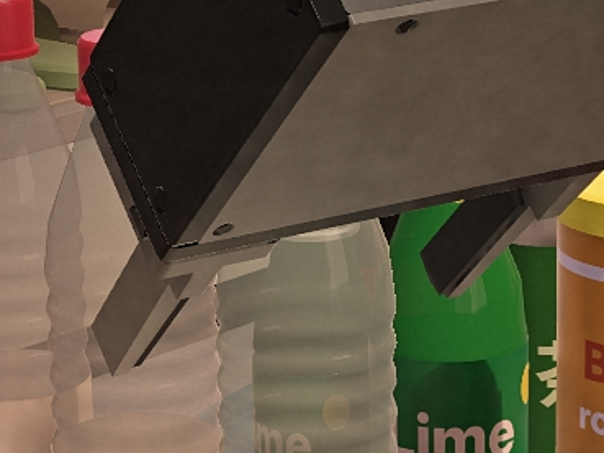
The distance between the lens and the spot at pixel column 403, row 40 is 459 mm.
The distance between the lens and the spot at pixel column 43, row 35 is 2521 mm.
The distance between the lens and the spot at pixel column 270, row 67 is 459 mm.
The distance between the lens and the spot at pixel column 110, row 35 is 508 mm.
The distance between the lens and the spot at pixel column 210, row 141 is 482 mm.
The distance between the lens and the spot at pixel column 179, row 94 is 489 mm.
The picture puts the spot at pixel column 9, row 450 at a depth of 969 mm.
